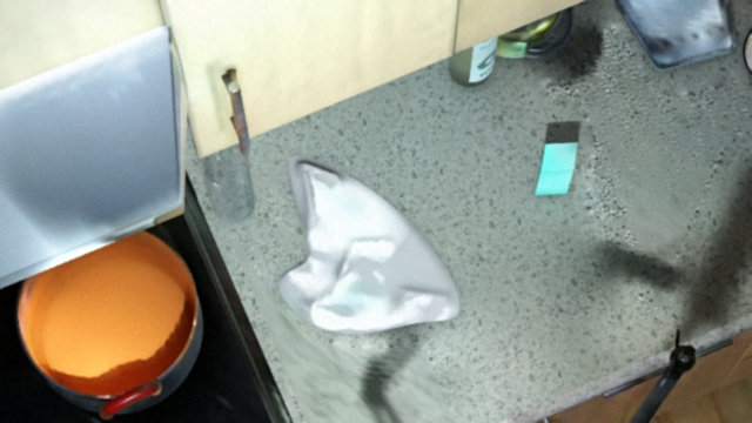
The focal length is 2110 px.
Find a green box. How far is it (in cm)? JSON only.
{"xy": [557, 168], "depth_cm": 285.5}
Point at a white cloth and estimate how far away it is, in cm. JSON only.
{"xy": [351, 276], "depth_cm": 292.2}
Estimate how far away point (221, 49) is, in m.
2.09
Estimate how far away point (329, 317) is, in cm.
290.6
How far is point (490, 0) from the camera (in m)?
2.29
